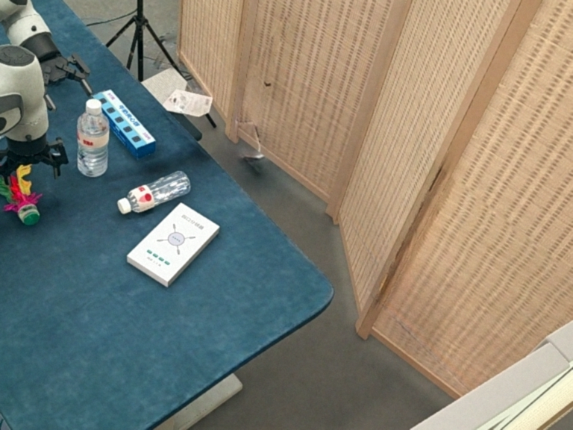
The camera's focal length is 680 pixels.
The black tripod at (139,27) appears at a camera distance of 2.61m.
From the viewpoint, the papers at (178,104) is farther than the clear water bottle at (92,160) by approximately 0.64m.
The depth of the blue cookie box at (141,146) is 1.65m.
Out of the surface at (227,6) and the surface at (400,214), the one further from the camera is the surface at (227,6).
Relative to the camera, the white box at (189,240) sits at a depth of 1.52m.
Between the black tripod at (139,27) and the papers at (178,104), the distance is 0.58m.
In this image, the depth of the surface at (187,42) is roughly 2.87m.
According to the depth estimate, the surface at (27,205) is 1.49m from the camera.
